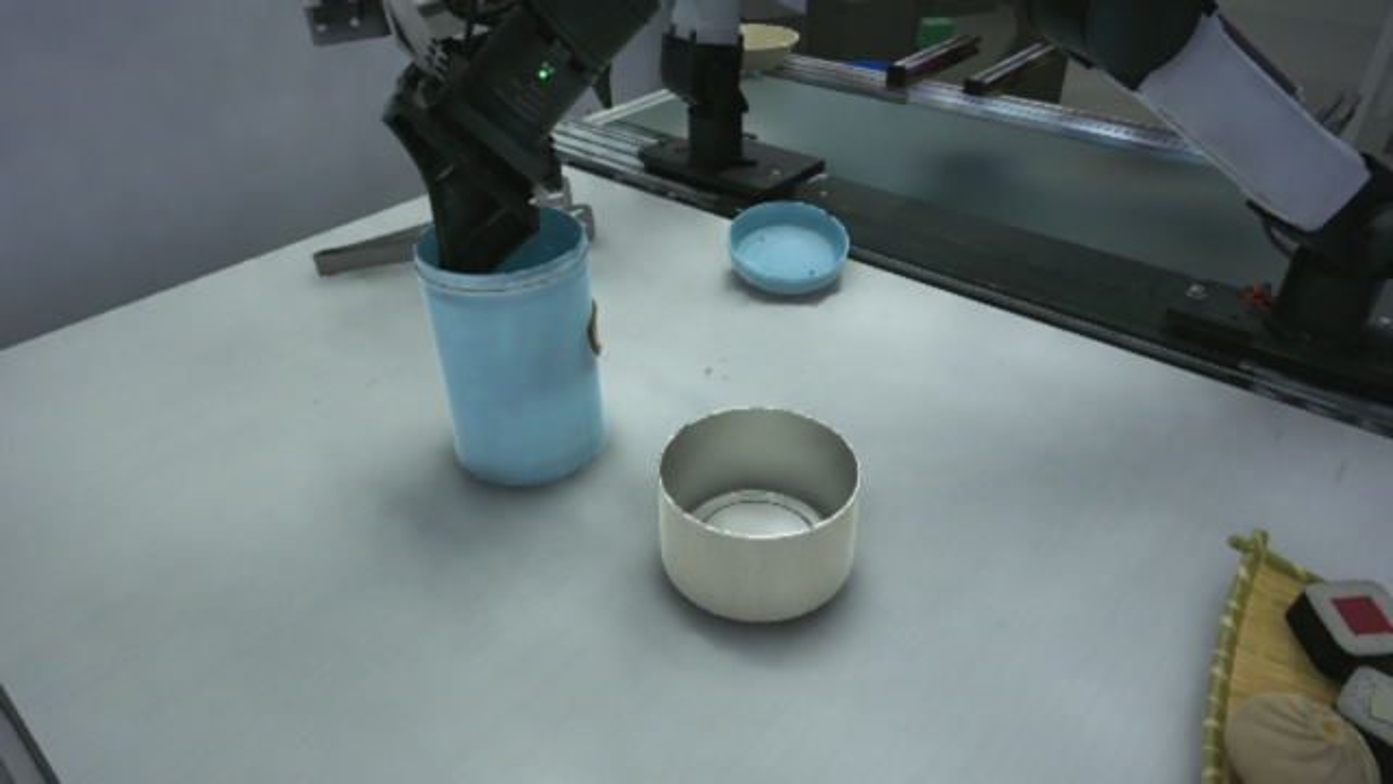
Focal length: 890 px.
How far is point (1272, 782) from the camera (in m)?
0.377
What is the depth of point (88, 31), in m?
0.788
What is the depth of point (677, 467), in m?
0.535
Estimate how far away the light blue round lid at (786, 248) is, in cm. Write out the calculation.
True size ≈ 11.1 cm
Edges: (729, 248), (848, 248)
Size in the image = 848 - 729 = 119 px
Depth = focal length · true size / size in the image = 890 · 11.1 / 119 = 83.0 cm
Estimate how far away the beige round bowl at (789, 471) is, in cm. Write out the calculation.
True size ≈ 13.1 cm
Edges: (759, 407), (759, 620)
Size in the image = 620 - 407 = 213 px
Depth = focal length · true size / size in the image = 890 · 13.1 / 213 = 54.7 cm
